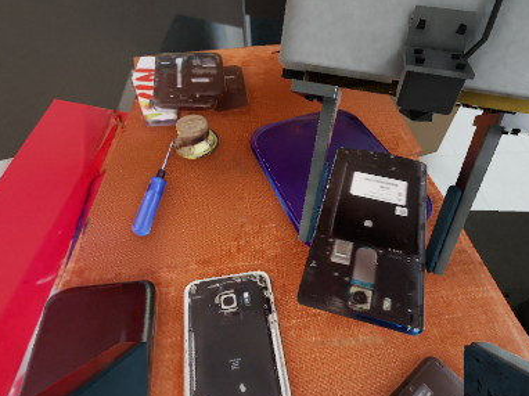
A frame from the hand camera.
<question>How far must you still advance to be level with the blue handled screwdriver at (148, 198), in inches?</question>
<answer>8.1 in</answer>
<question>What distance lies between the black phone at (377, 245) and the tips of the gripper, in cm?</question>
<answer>13.9 cm</answer>
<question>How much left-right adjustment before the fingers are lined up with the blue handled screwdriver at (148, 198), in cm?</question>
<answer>left 13.3 cm</answer>
